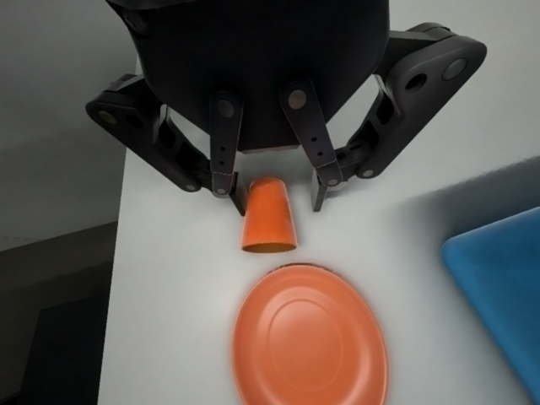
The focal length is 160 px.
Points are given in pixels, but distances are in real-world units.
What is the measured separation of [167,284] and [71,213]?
1.03 metres

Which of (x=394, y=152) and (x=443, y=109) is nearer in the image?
(x=394, y=152)

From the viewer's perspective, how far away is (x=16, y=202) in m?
0.59

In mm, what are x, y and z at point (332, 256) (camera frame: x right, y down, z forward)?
(50, 44, 129)

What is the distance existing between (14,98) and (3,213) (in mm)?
675

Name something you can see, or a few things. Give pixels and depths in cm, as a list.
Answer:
- orange toy tumbler [268, 234]: 10.0 cm

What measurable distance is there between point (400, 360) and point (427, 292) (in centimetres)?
4.9

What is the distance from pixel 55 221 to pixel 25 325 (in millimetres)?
517

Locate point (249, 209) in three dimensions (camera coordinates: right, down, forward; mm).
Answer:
(-15, 5, 117)

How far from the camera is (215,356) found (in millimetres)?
114

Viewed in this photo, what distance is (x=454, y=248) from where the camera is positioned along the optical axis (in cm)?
10.9

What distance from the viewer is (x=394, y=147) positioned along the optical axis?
7.5cm

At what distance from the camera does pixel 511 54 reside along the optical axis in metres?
0.18

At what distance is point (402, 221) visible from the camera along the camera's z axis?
5.21 inches

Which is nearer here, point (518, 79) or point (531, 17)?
point (518, 79)

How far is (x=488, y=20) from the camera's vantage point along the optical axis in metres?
0.20

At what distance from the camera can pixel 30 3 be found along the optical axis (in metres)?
0.23

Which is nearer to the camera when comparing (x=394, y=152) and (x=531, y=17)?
(x=394, y=152)
